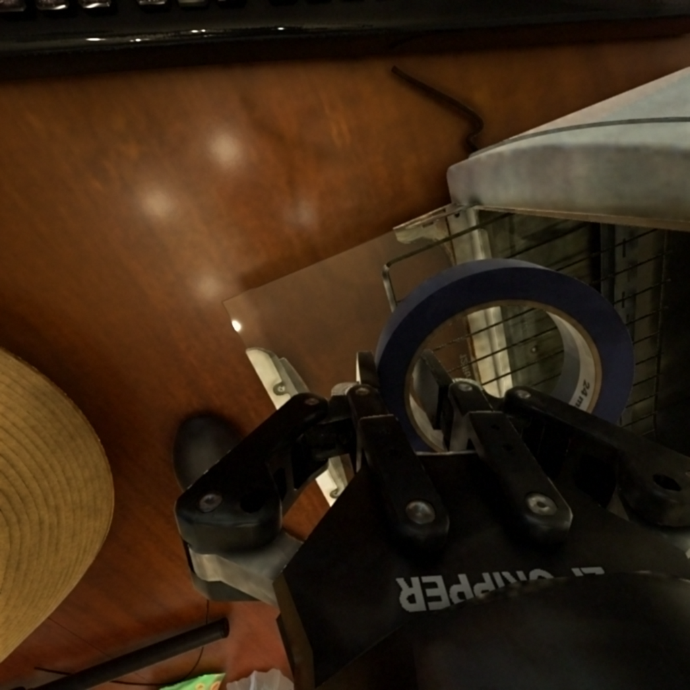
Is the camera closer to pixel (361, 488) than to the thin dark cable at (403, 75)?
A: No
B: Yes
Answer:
B
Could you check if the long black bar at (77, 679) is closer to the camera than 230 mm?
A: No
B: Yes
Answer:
A
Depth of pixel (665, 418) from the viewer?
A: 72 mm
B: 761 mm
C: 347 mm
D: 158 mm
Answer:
C
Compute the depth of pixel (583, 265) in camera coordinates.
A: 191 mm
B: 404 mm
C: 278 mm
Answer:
C
